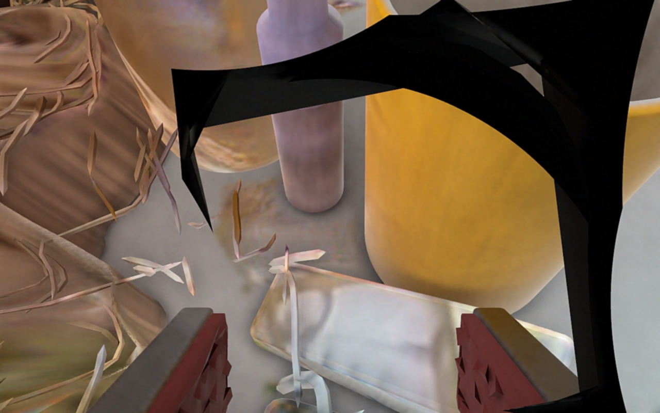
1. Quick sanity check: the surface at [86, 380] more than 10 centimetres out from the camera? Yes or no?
yes
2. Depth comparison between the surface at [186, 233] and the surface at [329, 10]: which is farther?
surface at [186, 233]
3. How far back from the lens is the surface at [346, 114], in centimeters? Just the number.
25.0
